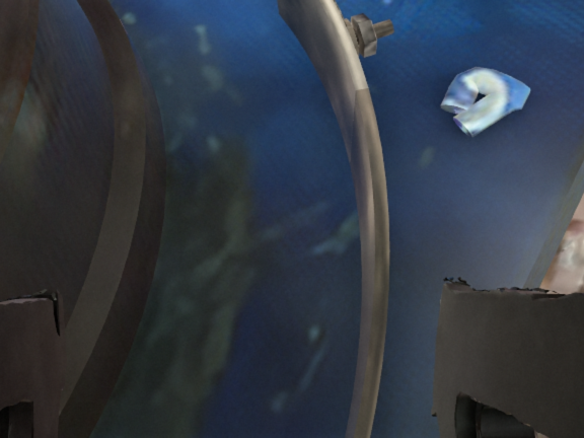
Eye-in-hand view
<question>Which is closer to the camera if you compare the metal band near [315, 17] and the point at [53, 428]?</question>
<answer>The point at [53, 428]</answer>
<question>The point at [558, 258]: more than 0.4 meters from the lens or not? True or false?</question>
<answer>True</answer>
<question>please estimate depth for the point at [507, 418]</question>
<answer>Around 0.079 meters</answer>
